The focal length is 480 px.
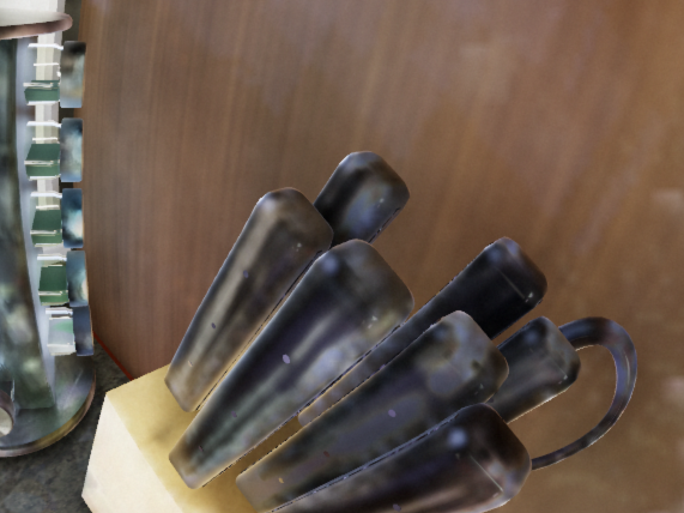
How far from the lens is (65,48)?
256mm

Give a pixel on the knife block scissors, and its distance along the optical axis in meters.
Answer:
(613, 331), 0.134 meters

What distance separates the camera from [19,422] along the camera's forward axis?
1.071ft

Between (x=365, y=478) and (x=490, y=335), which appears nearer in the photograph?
(x=365, y=478)

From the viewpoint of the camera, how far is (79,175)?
29.9 cm

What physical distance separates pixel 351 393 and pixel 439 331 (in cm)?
3.2

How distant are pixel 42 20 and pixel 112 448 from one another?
0.778ft

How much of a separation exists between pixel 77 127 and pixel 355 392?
0.935ft

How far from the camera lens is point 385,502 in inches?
3.37

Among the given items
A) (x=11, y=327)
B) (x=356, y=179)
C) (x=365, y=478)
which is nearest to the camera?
(x=365, y=478)

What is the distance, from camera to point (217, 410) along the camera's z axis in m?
0.116

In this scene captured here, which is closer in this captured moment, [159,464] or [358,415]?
[358,415]

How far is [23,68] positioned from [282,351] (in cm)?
27.7

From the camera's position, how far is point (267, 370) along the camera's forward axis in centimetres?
9.6

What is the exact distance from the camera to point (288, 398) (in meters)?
0.095

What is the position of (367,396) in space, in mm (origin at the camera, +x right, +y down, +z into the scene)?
(6, 31, 104)

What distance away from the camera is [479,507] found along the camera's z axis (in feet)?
0.235

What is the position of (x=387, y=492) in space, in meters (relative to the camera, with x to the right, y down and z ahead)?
(0.009, 0.045, 0.084)
